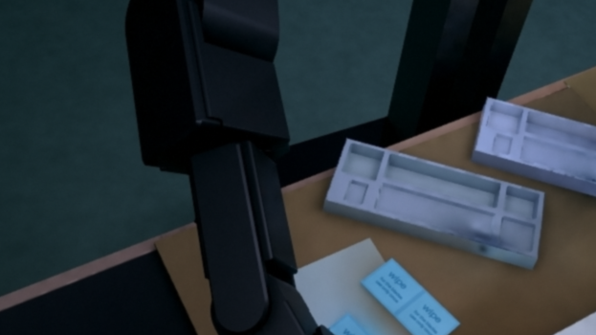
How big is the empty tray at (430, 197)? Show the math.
Real size ≈ 25.0 cm
Edge pixels: (333, 173), (540, 231)
Size in the image = sqrt((540 - 333)^2 + (231 - 173)^2) = 215 px
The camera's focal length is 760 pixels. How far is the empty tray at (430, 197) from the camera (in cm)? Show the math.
Distance from the camera = focal length * real size / size in the image = 760 * 25.0 / 215 = 88.4 cm
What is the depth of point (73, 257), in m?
1.65
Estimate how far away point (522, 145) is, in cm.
97.2
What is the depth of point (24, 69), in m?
1.98
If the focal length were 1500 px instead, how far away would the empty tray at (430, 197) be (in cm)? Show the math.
Distance from the camera = focal length * real size / size in the image = 1500 * 25.0 / 215 = 174.4 cm
